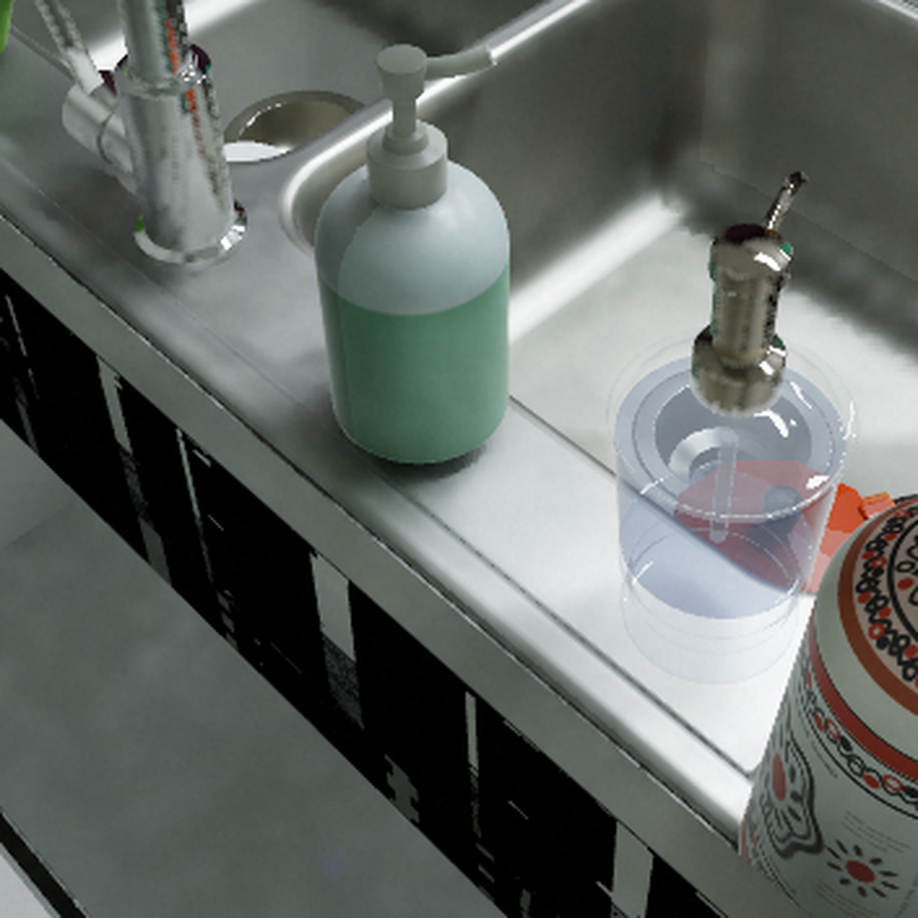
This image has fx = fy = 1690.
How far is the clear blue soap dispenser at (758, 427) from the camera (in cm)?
57.2
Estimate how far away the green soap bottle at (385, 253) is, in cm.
66.2
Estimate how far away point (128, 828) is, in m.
1.459
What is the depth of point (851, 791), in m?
0.469
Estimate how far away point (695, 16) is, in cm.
103.7
